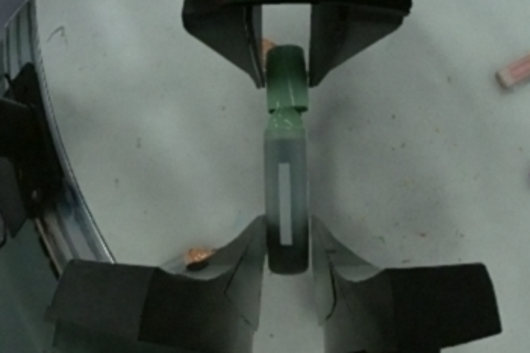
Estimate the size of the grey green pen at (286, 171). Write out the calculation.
Real size ≈ 9.0 cm
Edges: (286, 107), (286, 275)
Apparent size = 275 - 107 = 168 px
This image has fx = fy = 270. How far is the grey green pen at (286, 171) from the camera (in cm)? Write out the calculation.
Depth = focal length × real size / apparent size = 270 × 9.0 / 168 = 14.5 cm
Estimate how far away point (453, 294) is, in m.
0.034
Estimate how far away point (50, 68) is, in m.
0.197
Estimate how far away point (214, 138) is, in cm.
21.1
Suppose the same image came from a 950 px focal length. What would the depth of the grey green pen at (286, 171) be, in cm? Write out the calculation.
Depth = focal length × real size / apparent size = 950 × 9.0 / 168 = 50.9 cm
